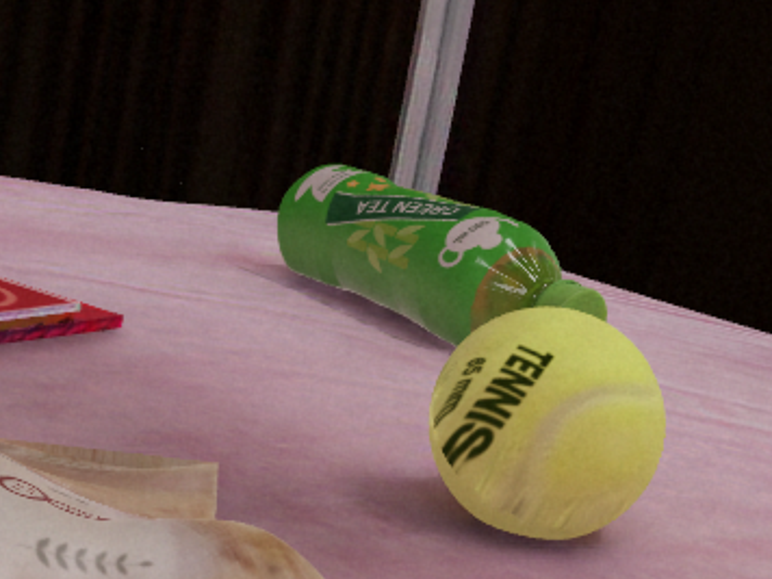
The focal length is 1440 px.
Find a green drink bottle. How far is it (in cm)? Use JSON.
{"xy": [456, 261], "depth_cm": 65.8}
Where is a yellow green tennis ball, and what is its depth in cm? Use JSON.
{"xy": [595, 428], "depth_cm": 38.3}
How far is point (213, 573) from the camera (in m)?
0.235
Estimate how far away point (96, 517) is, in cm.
24.9
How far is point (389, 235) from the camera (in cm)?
70.2
